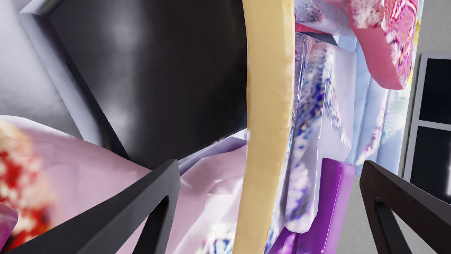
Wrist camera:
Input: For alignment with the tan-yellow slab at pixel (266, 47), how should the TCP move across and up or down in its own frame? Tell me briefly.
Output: Shift 0.002 meters to the left and 0.049 meters up.
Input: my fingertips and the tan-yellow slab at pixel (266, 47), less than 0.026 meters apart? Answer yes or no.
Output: no
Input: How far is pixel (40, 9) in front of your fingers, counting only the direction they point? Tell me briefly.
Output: Pixel (40, 9) is 0.079 meters ahead.
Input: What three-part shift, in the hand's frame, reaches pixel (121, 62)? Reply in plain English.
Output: 0.109 meters to the left, 0.012 meters up and 0.102 meters forward from the fingertips.
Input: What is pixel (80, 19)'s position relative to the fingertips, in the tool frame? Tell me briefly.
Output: 0.125 meters to the left, 0.046 meters up and 0.093 meters forward.
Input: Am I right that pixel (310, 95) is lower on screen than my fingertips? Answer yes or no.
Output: No.
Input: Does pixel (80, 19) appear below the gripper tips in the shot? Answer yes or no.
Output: No.
